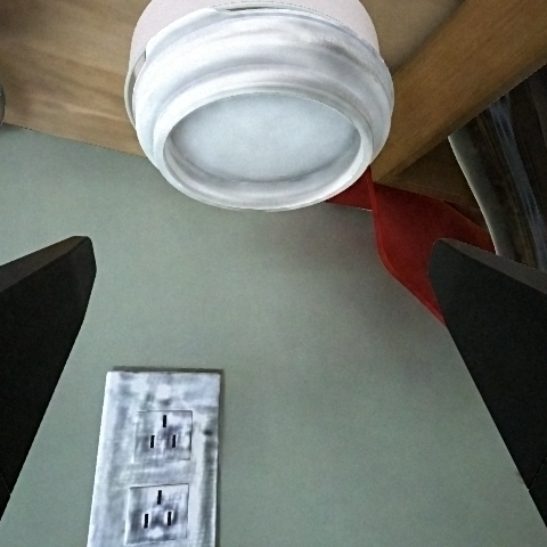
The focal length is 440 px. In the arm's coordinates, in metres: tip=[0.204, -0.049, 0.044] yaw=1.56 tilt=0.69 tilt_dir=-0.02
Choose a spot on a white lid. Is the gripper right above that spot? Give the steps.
White lid: at (316, 112)
Where the gripper would land: (261, 68)
Gap right in the image ≈ 0.020 m
Gap up in the image ≈ -0.019 m
Image right, in the arm's axes = (cos(yaw), sin(yaw)) = (cos(1.56), sin(1.56)) = (0.011, 1.000)
Image up, in the arm's axes = (-sin(yaw), cos(yaw)) = (-1.000, 0.011)
Move = gap right × image right + gap up × image up = 0.020 × (0.011, 1.000) + (-0.019) × (-1.000, 0.011) = (0.019, 0.020) m
Goal = tip + move = (0.204, -0.049) + (0.019, 0.020) = (0.223, -0.029) m
Distance to move = √(0.019² + 0.020²) = 0.028 m
Lined up (within 0.02 m)? 0.028 ≥ 0.02, so no
